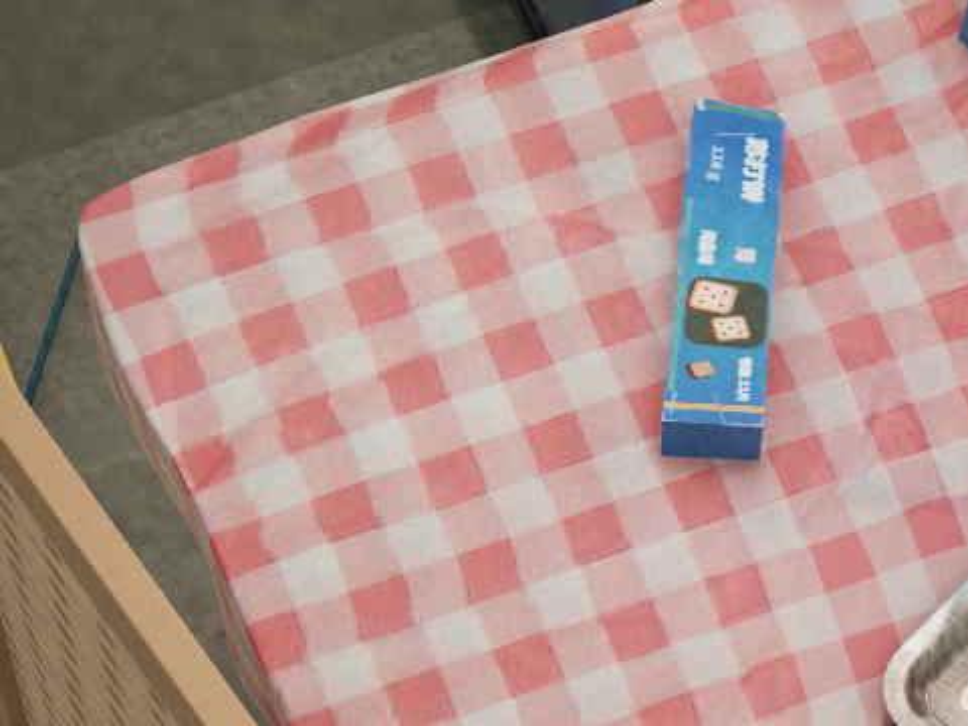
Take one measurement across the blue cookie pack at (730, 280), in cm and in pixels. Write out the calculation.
Real size ≈ 5.4 cm
Edges: (675, 276), (772, 283)
Size in the image = √((772 - 675)² + (283 - 276)²) = 97 px
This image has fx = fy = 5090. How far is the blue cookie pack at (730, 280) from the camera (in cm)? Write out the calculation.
Distance = focal length × real size / size in the image = 5090 × 5.4 / 97 = 283.4 cm
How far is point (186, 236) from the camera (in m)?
2.895
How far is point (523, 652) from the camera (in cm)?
277.4
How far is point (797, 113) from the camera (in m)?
2.942
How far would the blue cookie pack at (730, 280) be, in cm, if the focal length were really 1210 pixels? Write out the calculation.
Distance = focal length × real size / size in the image = 1210 × 5.4 / 97 = 67.4 cm
